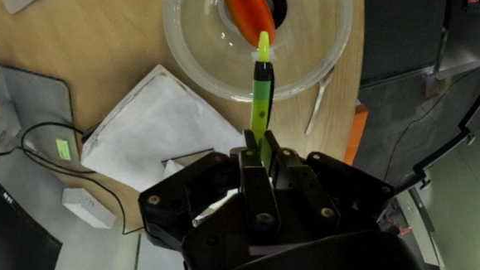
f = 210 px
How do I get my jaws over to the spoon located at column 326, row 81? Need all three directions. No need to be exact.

Right by 13 centimeters, up by 3 centimeters and forward by 14 centimeters.

